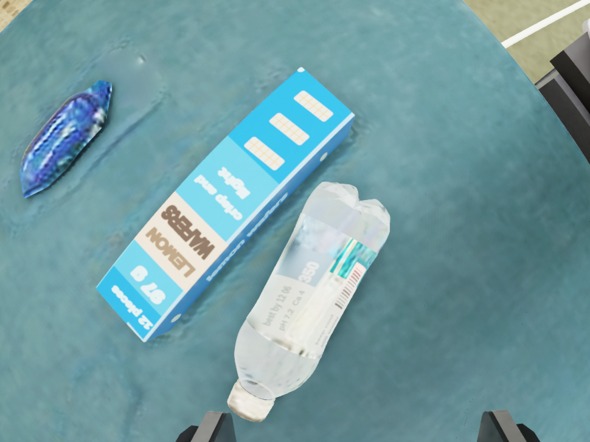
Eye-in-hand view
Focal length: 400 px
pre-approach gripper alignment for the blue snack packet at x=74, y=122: left 22.3 cm, up 13.0 cm
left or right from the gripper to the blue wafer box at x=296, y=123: left
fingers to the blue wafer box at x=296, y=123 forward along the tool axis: 15.7 cm
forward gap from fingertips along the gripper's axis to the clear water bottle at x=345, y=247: 13.3 cm
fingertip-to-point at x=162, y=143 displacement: left 15.2 cm, up 10.5 cm, forward 19.7 cm
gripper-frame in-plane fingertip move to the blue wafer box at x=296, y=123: left 3.6 cm, up 11.0 cm
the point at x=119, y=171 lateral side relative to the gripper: left
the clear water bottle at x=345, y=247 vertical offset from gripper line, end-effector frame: up 3.3 cm
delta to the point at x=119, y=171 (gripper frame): left 19.0 cm, up 8.6 cm, forward 19.0 cm
